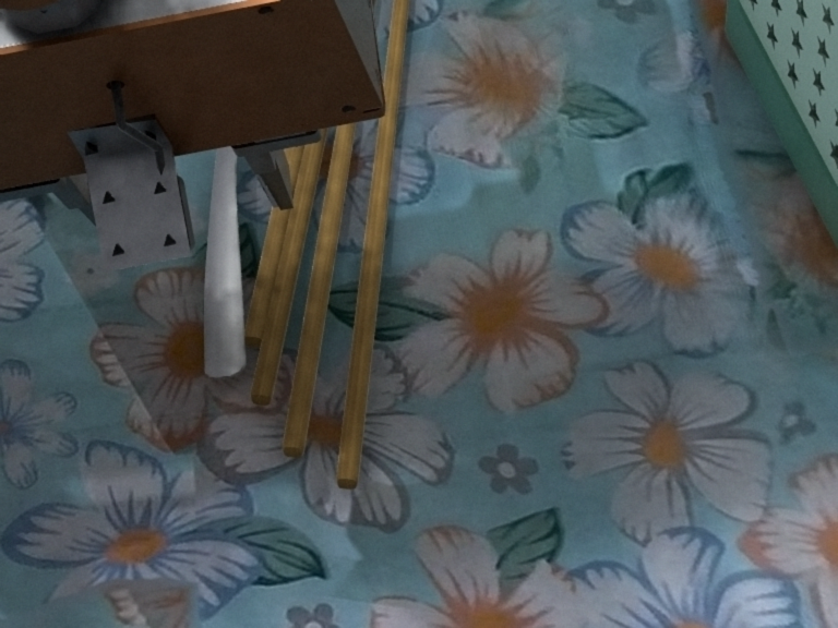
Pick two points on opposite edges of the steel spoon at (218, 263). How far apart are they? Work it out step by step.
True span ≈ 1.3 cm
Edge pixels: (206, 263), (241, 263)
Span in the image = 241 - 206 = 35 px
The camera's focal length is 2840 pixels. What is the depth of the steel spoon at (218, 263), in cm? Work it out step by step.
Depth = focal length × true span / span in the image = 2840 × 1.3 / 35 = 105.5 cm
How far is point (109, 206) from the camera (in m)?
0.85
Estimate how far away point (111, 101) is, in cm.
82.7
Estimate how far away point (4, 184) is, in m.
0.87
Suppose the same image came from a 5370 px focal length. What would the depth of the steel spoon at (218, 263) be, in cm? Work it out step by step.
Depth = focal length × true span / span in the image = 5370 × 1.3 / 35 = 199.5 cm
